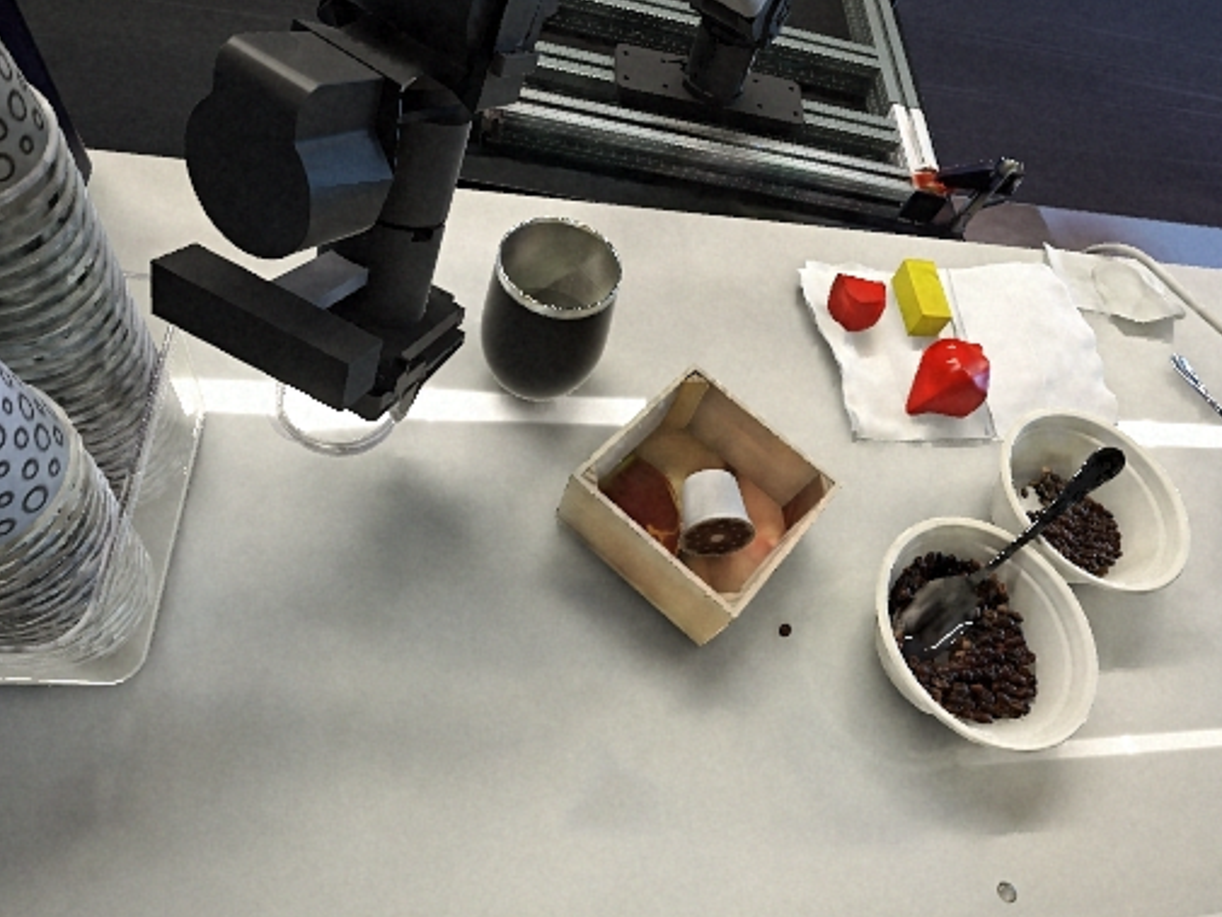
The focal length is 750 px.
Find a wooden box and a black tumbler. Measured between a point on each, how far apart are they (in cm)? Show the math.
Wooden box: at (765, 465), depth ≈ 53.7 cm
Black tumbler: at (557, 274), depth ≈ 53.6 cm
Gap in the image plane ≈ 20.1 cm
Depth gap = 53.7 - 53.6 = 0.1 cm
Distance = sqrt(gap in the image plane^2 + depth gap^2) = sqrt(20.1^2 + 0.1^2) = 20.1 cm
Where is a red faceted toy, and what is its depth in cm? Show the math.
Location: (942, 371)
Edges: (946, 415), (950, 338)
Apparent size = sqrt((950 - 946)^2 + (415 - 338)^2) = 77 px
Actual size ≈ 6.2 cm
Depth = focal length * actual size / apparent size = 750 * 6.2 / 77 = 60.4 cm
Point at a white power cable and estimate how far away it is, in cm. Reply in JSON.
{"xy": [1148, 262], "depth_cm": 74.4}
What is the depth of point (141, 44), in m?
1.82
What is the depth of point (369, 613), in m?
0.46
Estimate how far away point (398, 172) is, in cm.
32.4
